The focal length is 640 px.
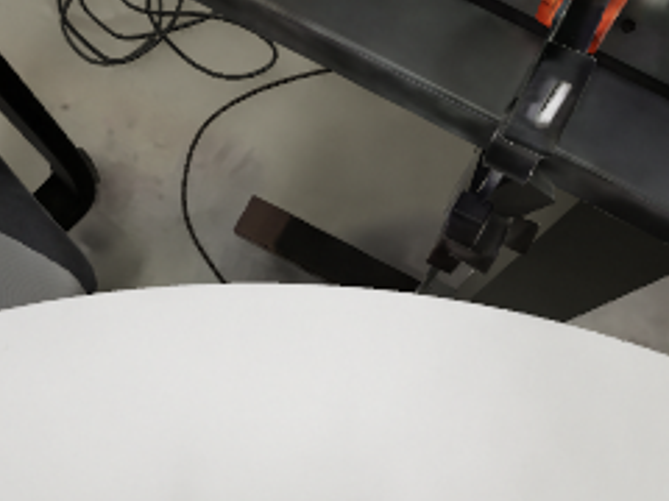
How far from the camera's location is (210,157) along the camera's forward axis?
3.480 ft

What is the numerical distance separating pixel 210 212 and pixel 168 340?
31.88 inches

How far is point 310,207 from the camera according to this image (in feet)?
3.417

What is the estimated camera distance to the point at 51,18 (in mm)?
1121

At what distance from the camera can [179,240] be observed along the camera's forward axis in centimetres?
102.2

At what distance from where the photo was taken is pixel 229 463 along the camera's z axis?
0.231 meters

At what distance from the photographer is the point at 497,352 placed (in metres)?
0.244

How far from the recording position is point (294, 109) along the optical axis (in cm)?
108.5

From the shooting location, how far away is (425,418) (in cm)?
23.7

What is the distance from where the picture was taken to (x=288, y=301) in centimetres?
24.8

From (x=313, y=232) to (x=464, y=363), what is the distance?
701 millimetres

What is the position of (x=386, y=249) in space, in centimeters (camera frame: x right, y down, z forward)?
(7.6, 0.6, 102.5)

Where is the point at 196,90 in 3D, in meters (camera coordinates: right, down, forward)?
(-0.230, -0.250, 1.091)

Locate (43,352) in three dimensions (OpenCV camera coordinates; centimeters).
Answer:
(-11.4, 4.0, 24.0)

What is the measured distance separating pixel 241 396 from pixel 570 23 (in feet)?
0.556
